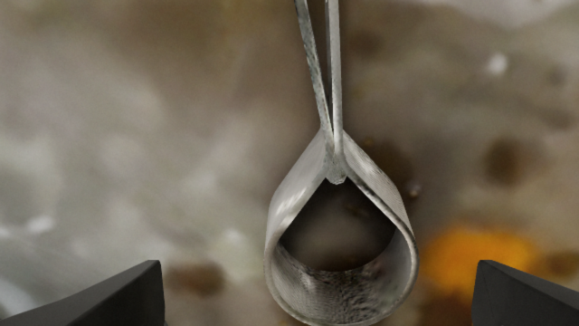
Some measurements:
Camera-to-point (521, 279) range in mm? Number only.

105

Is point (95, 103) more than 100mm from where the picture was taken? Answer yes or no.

yes

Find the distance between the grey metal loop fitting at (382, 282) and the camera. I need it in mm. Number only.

159

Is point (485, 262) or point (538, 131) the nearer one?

point (485, 262)

